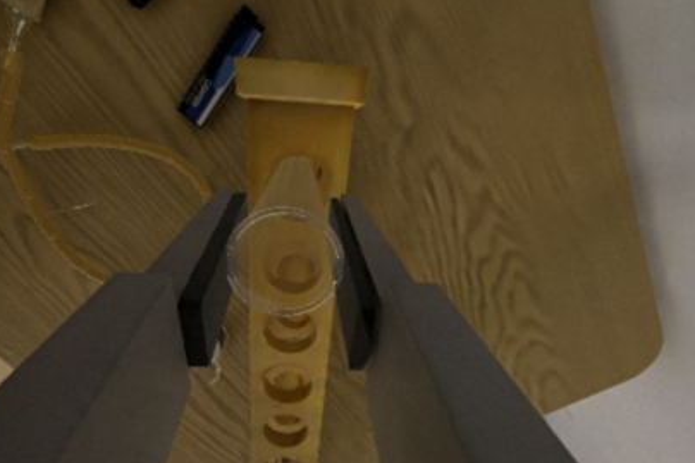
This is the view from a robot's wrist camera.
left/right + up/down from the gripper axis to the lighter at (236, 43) 38 millimetres left; 51 millimetres up
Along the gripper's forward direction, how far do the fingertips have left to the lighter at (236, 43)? around 183 millimetres
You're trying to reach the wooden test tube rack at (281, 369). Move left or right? left
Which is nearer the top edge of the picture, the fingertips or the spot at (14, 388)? the fingertips
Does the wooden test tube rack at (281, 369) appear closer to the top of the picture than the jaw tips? no
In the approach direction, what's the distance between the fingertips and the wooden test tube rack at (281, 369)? around 105 millimetres
